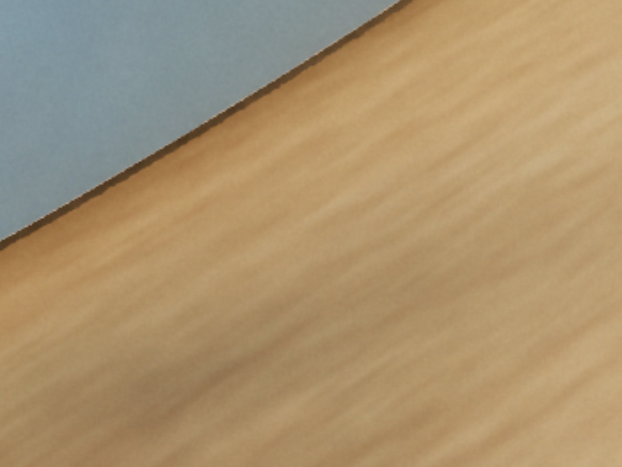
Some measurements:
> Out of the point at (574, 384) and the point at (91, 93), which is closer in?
point at (91, 93)
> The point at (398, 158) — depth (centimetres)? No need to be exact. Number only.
22
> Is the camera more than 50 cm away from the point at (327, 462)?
No.
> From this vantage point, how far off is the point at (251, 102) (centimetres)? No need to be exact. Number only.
22
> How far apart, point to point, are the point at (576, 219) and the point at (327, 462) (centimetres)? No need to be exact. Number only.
7
